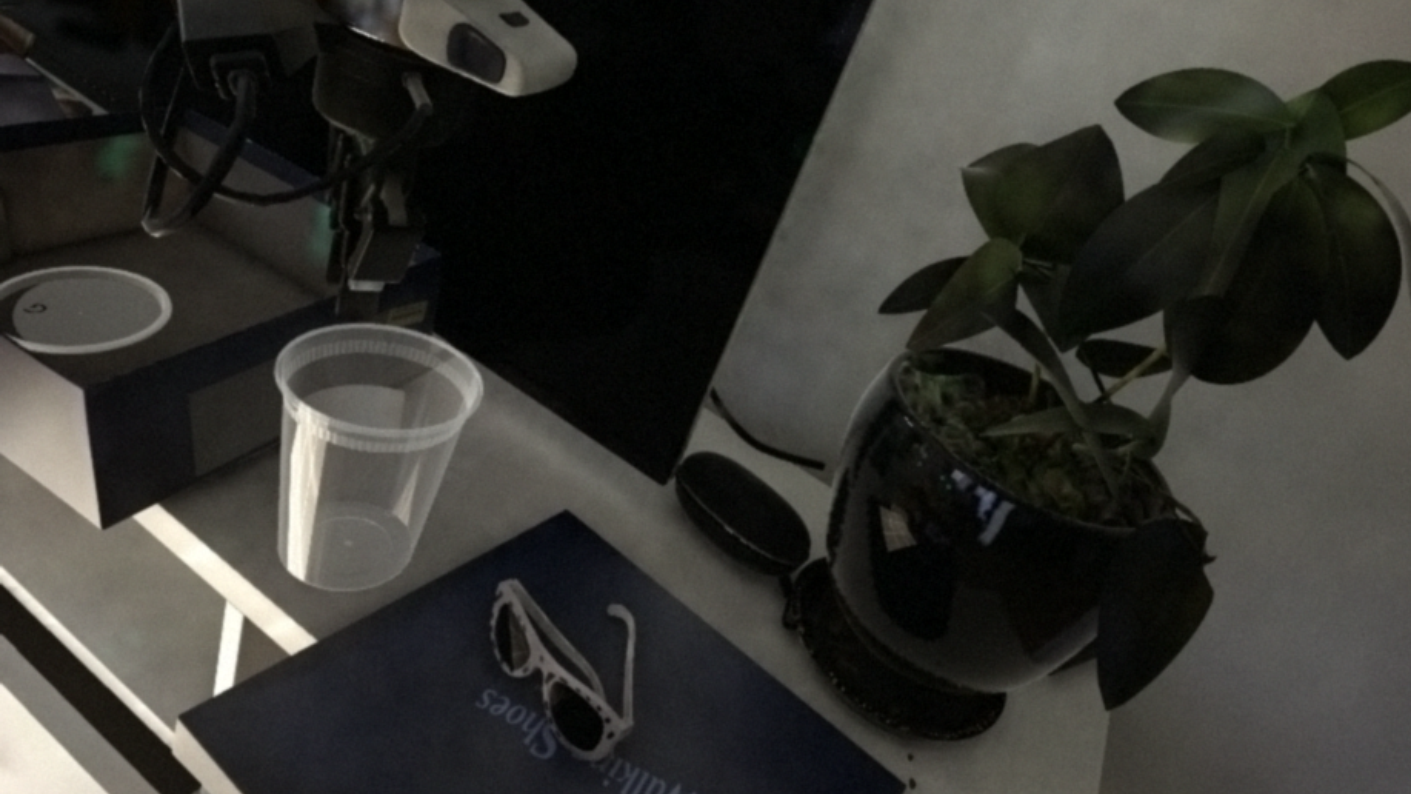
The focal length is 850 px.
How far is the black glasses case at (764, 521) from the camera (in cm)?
69.1
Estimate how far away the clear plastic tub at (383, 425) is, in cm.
56.1
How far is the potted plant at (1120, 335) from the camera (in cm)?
51.3
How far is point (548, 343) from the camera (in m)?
0.734
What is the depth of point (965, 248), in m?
0.825
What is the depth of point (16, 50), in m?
0.731
